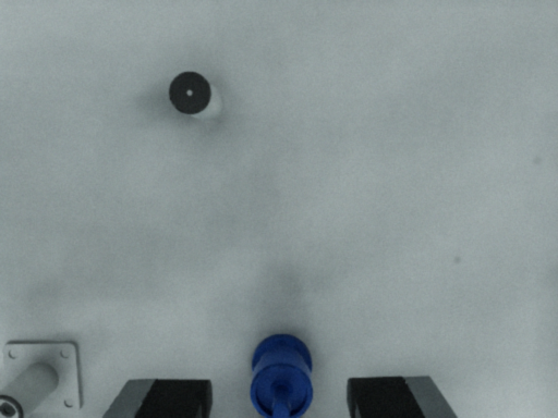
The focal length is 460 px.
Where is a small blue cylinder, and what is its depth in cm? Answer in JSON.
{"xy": [284, 355], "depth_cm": 9.9}
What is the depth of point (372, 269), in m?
0.11
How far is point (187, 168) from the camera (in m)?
0.10
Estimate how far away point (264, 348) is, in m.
0.11
